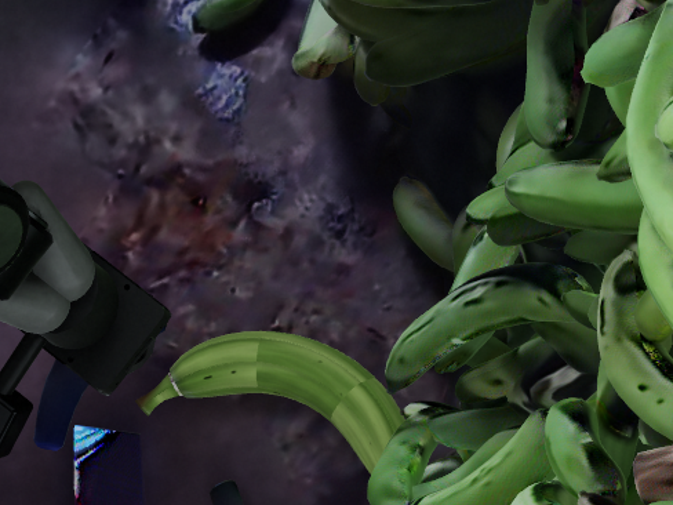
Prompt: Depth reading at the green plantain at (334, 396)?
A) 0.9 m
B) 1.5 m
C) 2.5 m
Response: C

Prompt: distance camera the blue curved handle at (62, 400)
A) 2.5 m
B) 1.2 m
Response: A

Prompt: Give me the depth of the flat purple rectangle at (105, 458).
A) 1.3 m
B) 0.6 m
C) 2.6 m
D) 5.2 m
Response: C

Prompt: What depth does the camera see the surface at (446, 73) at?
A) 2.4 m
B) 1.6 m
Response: A

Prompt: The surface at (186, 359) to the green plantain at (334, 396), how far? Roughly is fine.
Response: 0.1 m.

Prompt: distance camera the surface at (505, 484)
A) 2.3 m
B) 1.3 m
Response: A

